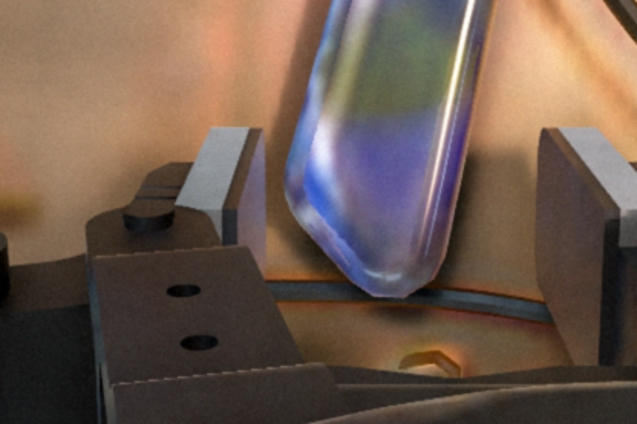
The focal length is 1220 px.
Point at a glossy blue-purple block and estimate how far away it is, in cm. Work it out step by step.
Location: (395, 48)
Edges: (311, 74), (476, 108)
Size in the image = √((476 − 311)² + (108 − 74)²) = 168 px
Actual size ≈ 2.4 cm
Distance = focal length × actual size / size in the image = 1220 × 2.4 / 168 = 17.4 cm
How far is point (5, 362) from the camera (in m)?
0.109
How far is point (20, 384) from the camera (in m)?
0.110
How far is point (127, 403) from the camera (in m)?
0.065
